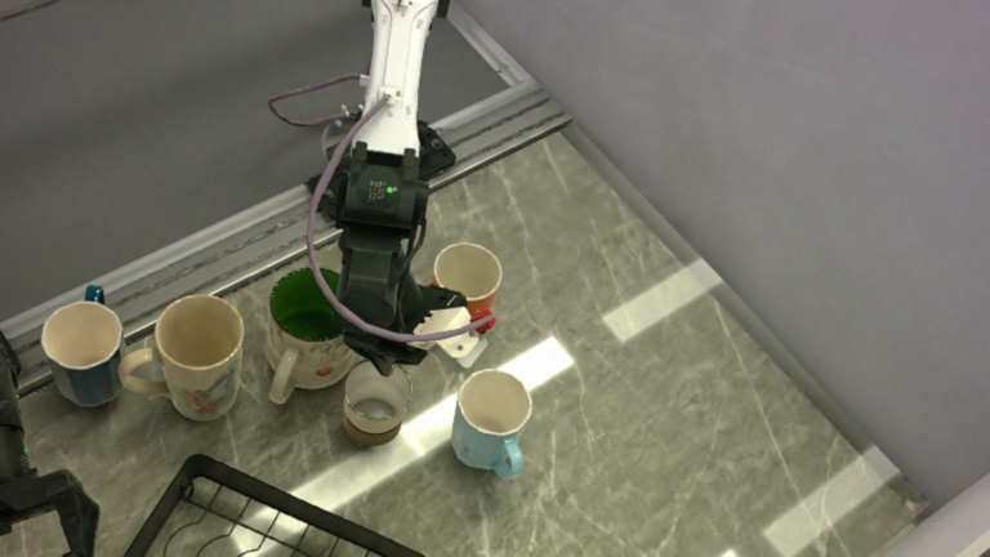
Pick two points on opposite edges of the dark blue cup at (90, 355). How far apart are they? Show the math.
True span ≈ 11.8 cm
Edge pixels: (65, 306), (112, 399)
Span in pixels = √((112 - 65)² + (399 - 306)²) = 104 px
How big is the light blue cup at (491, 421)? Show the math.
True span ≈ 12.0 cm
Edge pixels: (484, 469), (499, 370)
Span in pixels = √((499 - 484)² + (469 - 370)²) = 100 px
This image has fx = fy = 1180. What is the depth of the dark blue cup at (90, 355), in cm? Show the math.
Depth = focal length × true span / span in pixels = 1180 × 11.8 / 104 = 133.9 cm
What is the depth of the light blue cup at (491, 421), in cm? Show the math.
Depth = focal length × true span / span in pixels = 1180 × 12.0 / 100 = 141.6 cm
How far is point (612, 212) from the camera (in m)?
1.626
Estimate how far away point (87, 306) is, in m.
1.291
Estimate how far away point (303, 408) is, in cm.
138.4
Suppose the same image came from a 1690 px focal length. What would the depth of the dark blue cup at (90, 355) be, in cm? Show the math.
Depth = focal length × true span / span in pixels = 1690 × 11.8 / 104 = 191.8 cm
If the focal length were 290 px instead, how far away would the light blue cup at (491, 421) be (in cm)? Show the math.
Depth = focal length × true span / span in pixels = 290 × 12.0 / 100 = 34.8 cm
